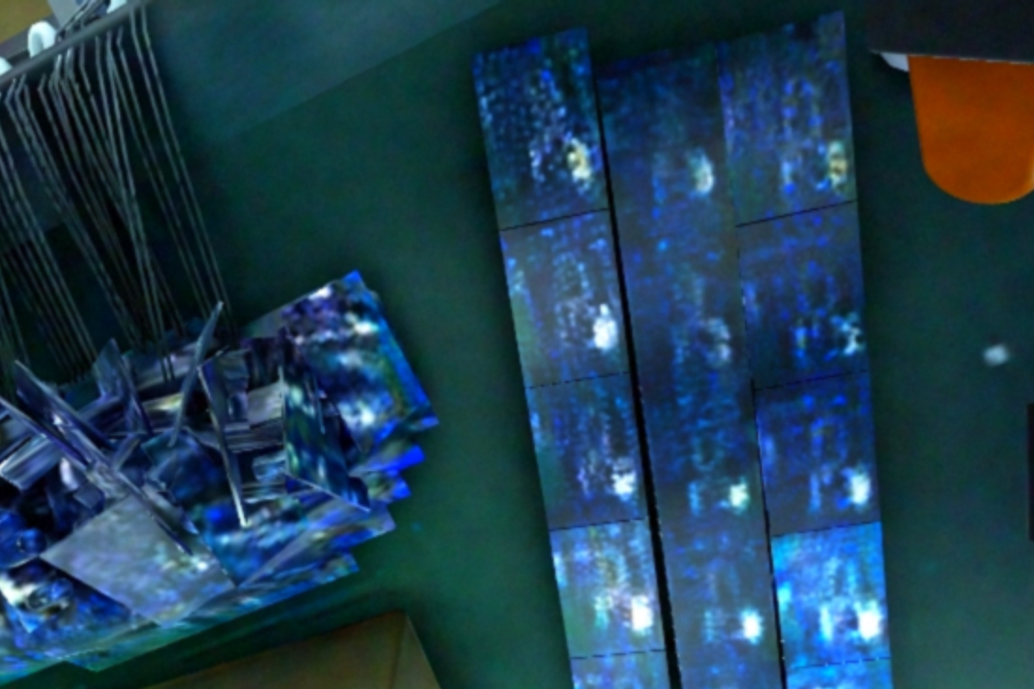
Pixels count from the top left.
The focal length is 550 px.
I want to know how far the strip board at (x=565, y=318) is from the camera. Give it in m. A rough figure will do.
0.14 m.
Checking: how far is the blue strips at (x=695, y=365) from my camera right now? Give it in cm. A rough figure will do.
14 cm.
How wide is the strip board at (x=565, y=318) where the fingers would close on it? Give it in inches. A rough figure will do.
1 in.
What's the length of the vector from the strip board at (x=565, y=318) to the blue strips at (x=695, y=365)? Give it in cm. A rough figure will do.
4 cm.
